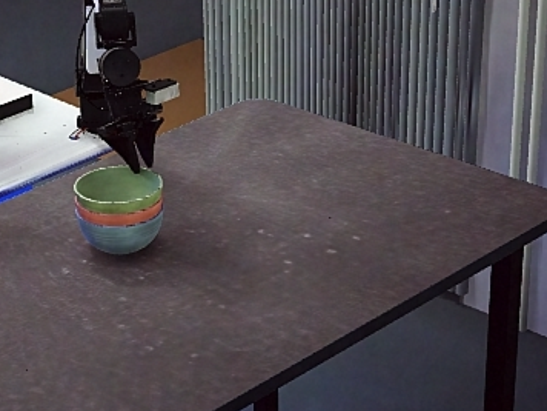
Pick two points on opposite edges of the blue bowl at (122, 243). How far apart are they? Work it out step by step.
Physical size ~ 12.8 cm
Edges: (82, 233), (159, 227)
Size in the image = sqrt((159 - 82)**2 + (233 - 227)**2) = 77 px
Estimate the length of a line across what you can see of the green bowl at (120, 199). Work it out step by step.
Physical size ~ 15.2 cm
Edges: (73, 190), (161, 190)
Size in the image = 161 - 73 = 88 px
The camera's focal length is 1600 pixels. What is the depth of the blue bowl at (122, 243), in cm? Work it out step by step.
Depth = focal length * physical size / size in the image = 1600 * 12.8 / 77 = 266.0 cm
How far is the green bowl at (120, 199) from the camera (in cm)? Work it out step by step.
Depth = focal length * physical size / size in the image = 1600 * 15.2 / 88 = 276.4 cm
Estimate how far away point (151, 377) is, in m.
2.323
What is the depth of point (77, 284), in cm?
259.6
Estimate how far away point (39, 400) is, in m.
2.289
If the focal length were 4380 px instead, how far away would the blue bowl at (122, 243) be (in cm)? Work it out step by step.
Depth = focal length * physical size / size in the image = 4380 * 12.8 / 77 = 728.1 cm
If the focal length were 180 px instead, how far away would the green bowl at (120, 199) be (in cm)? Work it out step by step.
Depth = focal length * physical size / size in the image = 180 * 15.2 / 88 = 31.1 cm
